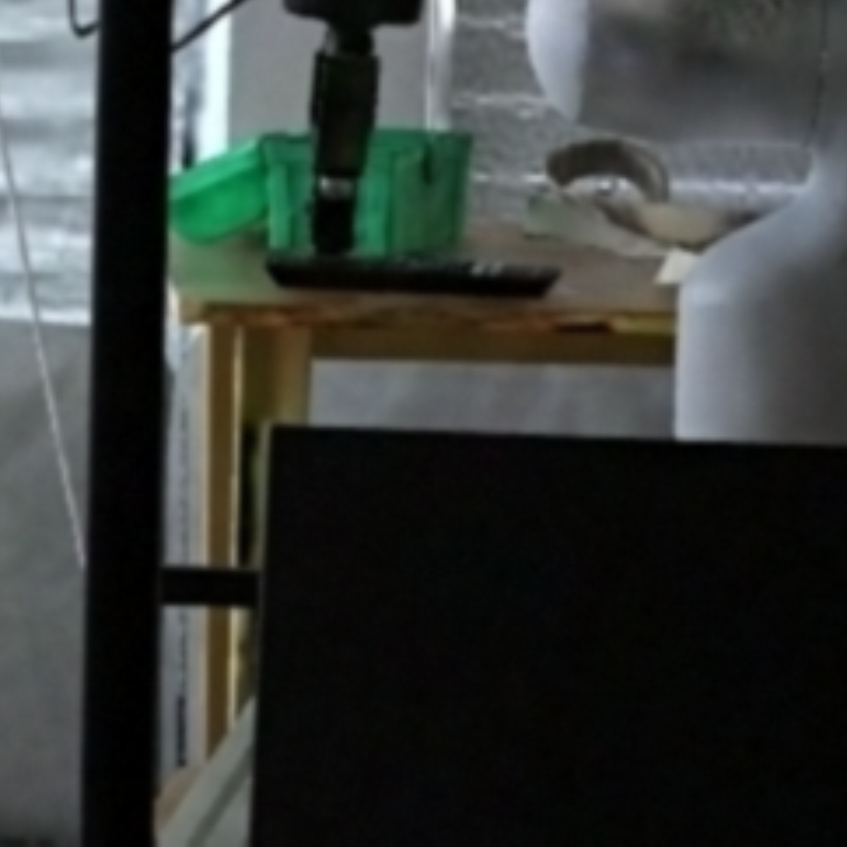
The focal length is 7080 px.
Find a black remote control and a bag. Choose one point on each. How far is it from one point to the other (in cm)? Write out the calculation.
Black remote control: pixel (537, 285), depth ≈ 365.7 cm
Bag: pixel (642, 236), depth ≈ 391.3 cm
Gap across the image ≈ 8.9 cm
Depth gap = 391.3 - 365.7 = 25.6 cm
Straight-line distance = √(gap across the image² + depth gap²) = √(8.9² + 25.6²) = 27.1 cm
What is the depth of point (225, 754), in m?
3.278
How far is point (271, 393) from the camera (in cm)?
367.0
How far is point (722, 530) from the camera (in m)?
2.592
